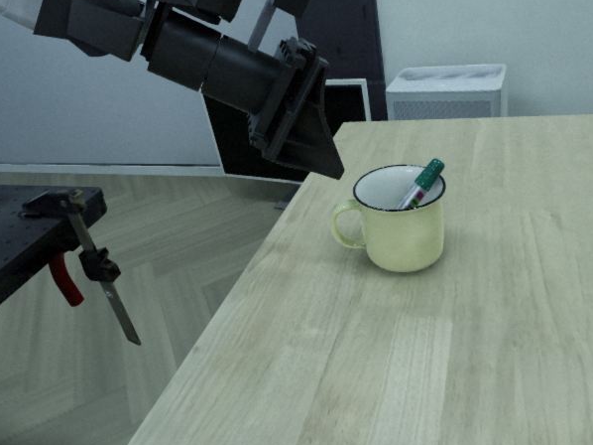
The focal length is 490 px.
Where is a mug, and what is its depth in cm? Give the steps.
Position in the image: (381, 192)
Edge pixels: (329, 215), (443, 220)
Span in the image = √((443 - 329)² + (220 - 215)²) = 114 px
Actual span ≈ 11.8 cm
Distance from the camera = focal length × actual span / span in the image = 490 × 11.8 / 114 = 50.7 cm
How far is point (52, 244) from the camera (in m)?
0.60
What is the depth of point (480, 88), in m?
1.45
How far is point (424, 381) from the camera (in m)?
0.40
